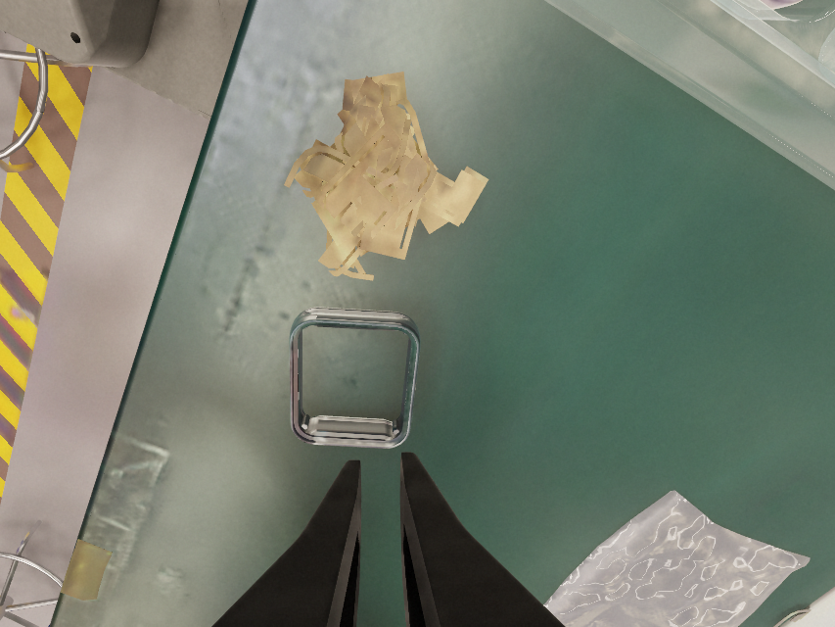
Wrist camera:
Prompt: offset fingertips→the spot at pixel (377, 194), gripper frame, all three axes
(Unit: inches) Roughly is fine.
Response: 0 inches to the left, 2 inches up, 2 inches forward

Prompt: How much lateral travel brings the tool tip in line with the spot at pixel (307, 421), in inches? Roughly is fine.
Response: 1 inch to the left

Prompt: In 3D, how far are the fingertips from the spot at pixel (391, 140), in inches? Roughly is fine.
Response: About 3 inches

Prompt: I want to know how far the spot at pixel (307, 421) is from the camera. (Unit: inches) Roughly is fine.
Response: About 7 inches

